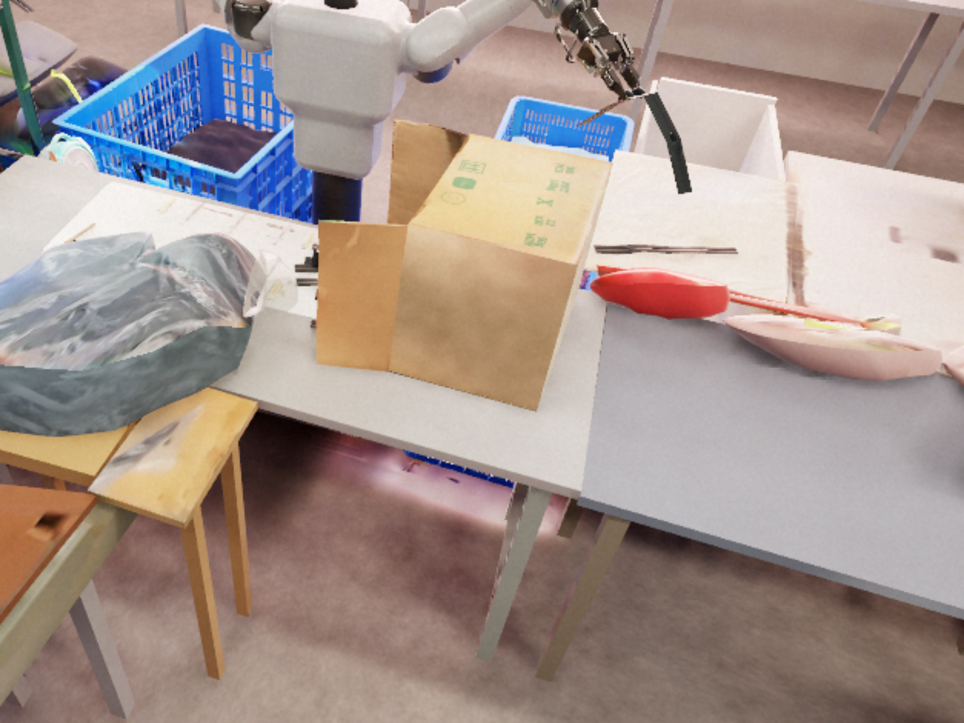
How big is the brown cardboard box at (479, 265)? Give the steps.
Real span: about 45.6 cm
Opposite edges: (318, 231), (577, 287)
Apparent span = sqrt((577 - 318)^2 + (287 - 231)^2) = 265 px
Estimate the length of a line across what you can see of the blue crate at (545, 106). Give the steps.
Real span: about 41.4 cm
Opposite edges: (504, 116), (630, 140)
Apparent span = sqrt((630 - 504)^2 + (140 - 116)^2) = 128 px
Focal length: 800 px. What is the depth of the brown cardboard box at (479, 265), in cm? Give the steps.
Depth = focal length * real span / apparent span = 800 * 45.6 / 265 = 137.7 cm
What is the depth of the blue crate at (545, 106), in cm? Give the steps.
Depth = focal length * real span / apparent span = 800 * 41.4 / 128 = 258.8 cm
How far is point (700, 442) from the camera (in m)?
1.498
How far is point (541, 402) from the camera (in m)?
1.546
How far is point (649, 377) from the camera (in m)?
1.614
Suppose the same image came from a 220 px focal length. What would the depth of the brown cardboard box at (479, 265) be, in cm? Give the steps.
Depth = focal length * real span / apparent span = 220 * 45.6 / 265 = 37.9 cm
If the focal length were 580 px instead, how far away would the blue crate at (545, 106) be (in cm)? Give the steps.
Depth = focal length * real span / apparent span = 580 * 41.4 / 128 = 187.6 cm
